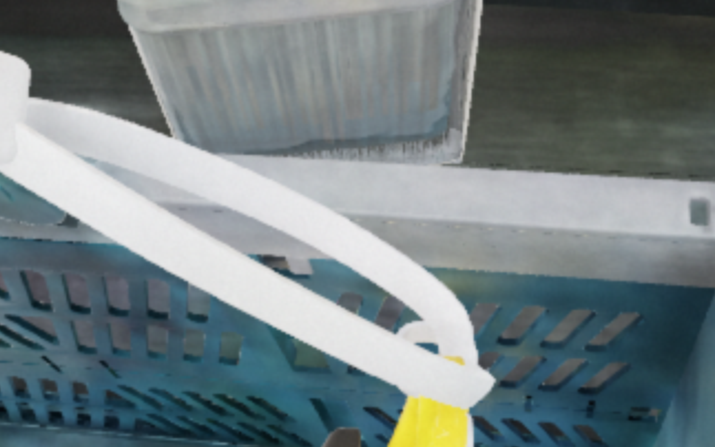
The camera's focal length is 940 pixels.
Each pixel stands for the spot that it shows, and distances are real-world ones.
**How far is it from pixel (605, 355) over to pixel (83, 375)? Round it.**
13 centimeters

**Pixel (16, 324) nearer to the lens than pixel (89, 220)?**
no

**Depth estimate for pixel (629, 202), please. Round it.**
14 centimeters

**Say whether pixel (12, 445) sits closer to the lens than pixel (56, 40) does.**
yes

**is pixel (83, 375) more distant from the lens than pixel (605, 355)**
yes

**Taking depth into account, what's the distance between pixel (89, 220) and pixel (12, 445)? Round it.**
25 centimeters

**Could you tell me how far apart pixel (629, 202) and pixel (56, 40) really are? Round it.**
30 centimeters

